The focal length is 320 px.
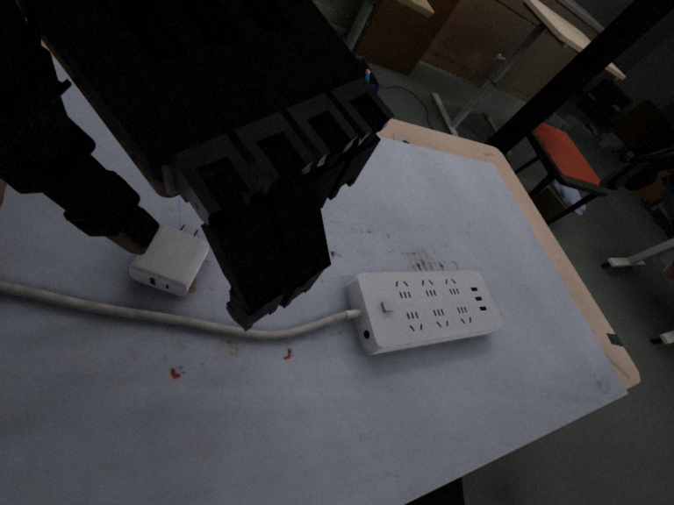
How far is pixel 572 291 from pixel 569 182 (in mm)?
1251

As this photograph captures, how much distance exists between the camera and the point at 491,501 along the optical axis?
3.439ft

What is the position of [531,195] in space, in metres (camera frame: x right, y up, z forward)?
(1.056, 0.312, 1.748)

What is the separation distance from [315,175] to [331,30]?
0.279 ft

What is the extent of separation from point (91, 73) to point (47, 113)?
0.06 metres

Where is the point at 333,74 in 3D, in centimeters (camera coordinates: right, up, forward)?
(-0.2, 9.4, 17.1)

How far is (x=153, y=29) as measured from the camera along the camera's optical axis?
15.0cm

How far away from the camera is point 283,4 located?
0.17 metres

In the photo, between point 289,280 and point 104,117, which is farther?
point 289,280

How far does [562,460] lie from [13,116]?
176.4 centimetres

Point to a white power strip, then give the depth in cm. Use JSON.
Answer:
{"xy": [431, 315], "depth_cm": 37.9}

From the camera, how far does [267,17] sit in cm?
17.6

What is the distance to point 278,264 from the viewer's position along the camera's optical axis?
0.17 m

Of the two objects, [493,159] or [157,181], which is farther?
[493,159]

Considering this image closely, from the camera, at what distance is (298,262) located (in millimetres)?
175

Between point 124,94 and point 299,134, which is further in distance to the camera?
point 299,134

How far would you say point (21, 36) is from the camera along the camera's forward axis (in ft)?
0.41

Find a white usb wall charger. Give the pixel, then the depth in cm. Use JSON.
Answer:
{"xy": [179, 248], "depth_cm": 28.4}

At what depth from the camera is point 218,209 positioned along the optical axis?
0.13m
